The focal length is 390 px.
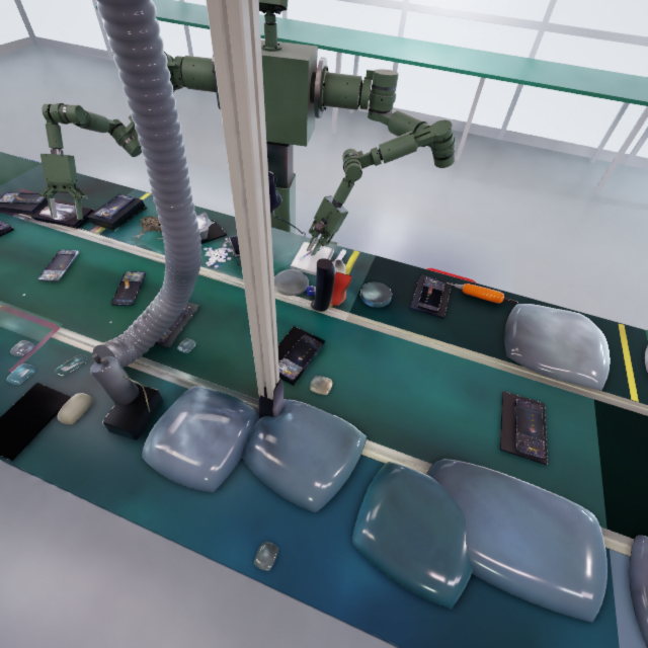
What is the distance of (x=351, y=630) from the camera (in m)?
1.389

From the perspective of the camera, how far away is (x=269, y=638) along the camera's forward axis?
4.469 feet

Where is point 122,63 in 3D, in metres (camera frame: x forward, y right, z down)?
(0.612, -0.315, -0.407)

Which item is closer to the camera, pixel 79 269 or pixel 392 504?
pixel 392 504

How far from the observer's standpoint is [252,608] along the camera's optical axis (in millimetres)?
1415

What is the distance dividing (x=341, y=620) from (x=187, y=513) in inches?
16.06

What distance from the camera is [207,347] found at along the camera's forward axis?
1241mm

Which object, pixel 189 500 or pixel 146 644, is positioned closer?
pixel 189 500

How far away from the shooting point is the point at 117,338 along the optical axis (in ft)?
3.757

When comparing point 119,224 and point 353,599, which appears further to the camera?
point 119,224

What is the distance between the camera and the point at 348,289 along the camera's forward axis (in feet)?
4.762

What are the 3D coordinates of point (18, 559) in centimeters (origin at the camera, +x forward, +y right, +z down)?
(147.4, -114.7, 88.5)

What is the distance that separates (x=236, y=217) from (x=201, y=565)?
1.445 metres

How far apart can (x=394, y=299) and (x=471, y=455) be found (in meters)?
0.597

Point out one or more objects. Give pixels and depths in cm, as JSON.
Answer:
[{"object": "dark rectangular electronics", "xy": [298, 362], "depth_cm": 120.8}, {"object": "gray hose", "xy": [179, 232], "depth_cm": 86.9}, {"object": "orange screwdriver", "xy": [483, 293], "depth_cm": 142.6}]

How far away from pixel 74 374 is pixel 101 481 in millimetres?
360

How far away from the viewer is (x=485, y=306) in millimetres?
1431

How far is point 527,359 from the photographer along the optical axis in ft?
4.096
